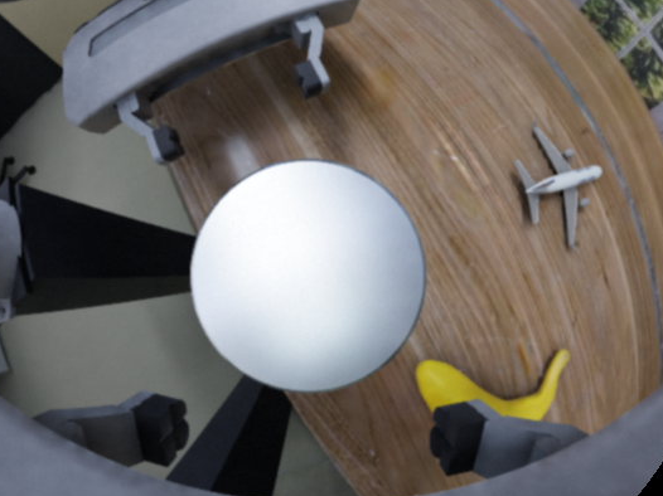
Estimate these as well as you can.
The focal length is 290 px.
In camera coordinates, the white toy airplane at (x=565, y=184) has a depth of 8.6 inches.
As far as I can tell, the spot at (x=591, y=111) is 9.9 inches from the camera.
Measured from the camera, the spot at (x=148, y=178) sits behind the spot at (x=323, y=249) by 39.1 inches.
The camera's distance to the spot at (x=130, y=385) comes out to 40.2 inches.
